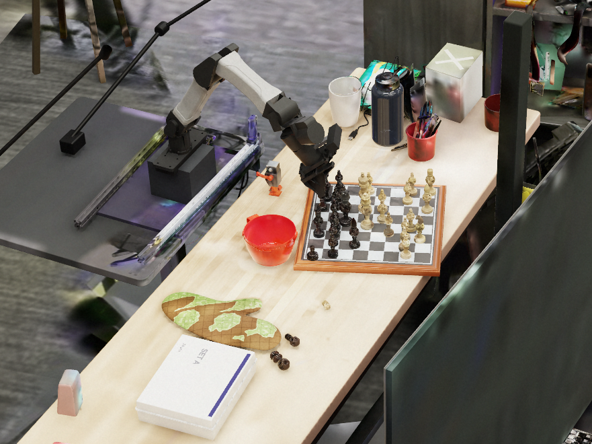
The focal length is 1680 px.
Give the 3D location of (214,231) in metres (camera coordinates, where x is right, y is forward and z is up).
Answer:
(-0.218, 4.504, -0.024)

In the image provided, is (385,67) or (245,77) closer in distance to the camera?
(245,77)

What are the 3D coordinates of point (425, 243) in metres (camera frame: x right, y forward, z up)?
(0.338, 4.388, -0.057)

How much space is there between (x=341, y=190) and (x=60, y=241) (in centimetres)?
84.8

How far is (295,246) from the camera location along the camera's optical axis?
14.555 ft

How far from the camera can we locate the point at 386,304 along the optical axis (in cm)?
423.4

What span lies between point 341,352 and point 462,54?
3.831ft

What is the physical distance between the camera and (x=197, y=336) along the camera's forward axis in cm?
416.6

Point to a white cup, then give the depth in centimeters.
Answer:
(339,95), 478.4 centimeters

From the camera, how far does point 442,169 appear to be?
4.684 m

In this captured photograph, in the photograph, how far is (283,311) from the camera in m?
4.228

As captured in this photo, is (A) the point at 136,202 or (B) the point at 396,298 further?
(A) the point at 136,202

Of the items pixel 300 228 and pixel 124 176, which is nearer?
pixel 300 228

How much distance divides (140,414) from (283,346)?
1.364ft

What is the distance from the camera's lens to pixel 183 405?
3.881 metres

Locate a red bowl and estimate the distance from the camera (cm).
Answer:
(270, 235), 444.3 cm

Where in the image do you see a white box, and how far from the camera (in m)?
(195, 391), 3.915 m

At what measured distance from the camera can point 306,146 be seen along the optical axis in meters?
4.386

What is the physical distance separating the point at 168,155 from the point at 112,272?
39.1 cm

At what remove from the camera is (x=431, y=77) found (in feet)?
15.835
